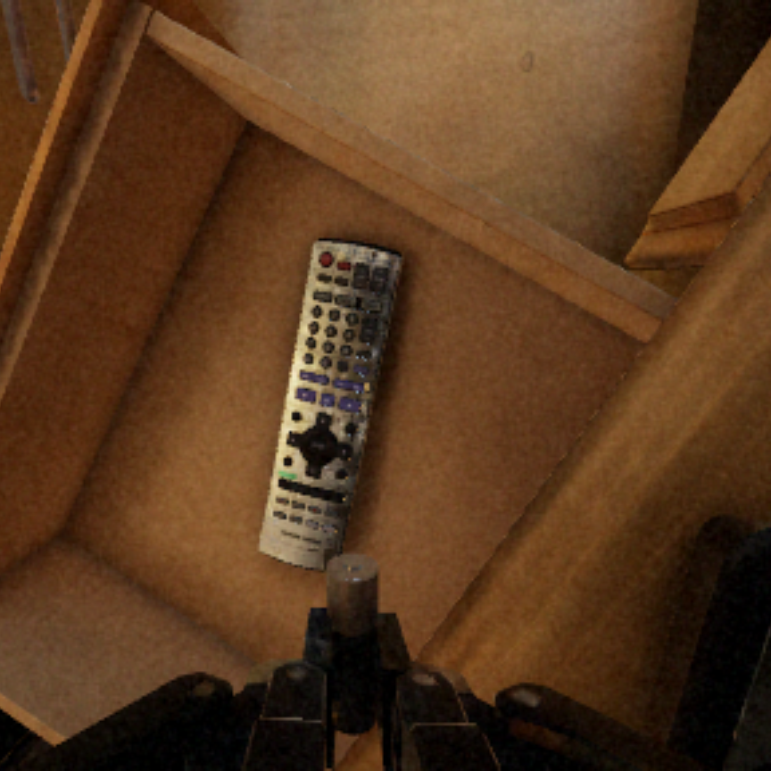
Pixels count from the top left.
Q1. What side-to-side motion aligns the claw with the grey remote control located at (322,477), in millimetres? Return JSON. Count right as positive.
A1. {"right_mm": -11}

Q2. How far must I push the gripper forward so the fingertips line up with the grey remote control, in millimetres? Return JSON.
A2. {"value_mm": 164}

